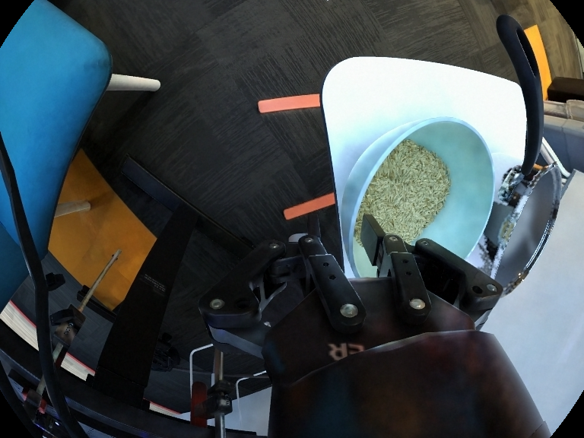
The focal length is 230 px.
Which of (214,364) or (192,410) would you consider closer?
(192,410)

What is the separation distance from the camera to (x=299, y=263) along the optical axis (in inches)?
4.80

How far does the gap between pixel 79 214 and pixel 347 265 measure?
3.529ft

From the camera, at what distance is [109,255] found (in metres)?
0.811

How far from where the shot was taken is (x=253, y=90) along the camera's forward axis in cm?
68.4

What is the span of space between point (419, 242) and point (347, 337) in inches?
3.12

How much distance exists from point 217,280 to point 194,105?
0.718m

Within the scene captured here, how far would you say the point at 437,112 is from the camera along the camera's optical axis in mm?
189

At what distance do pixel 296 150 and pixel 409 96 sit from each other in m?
0.641

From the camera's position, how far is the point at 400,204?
19.2cm

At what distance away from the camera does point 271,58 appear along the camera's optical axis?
25.50 inches

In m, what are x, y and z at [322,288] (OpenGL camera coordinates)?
(0.011, -0.026, -0.083)

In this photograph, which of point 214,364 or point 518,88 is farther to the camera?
point 214,364

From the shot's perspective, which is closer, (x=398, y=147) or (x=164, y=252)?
(x=398, y=147)

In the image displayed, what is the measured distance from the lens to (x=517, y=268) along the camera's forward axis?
216 mm

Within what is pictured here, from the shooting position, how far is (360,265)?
0.590 feet

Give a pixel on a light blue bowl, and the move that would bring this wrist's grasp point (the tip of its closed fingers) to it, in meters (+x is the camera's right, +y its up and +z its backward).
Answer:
[473,155], offset (0.118, 0.059, 0.020)

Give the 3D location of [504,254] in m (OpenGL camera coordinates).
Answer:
(0.320, -0.053, -0.245)
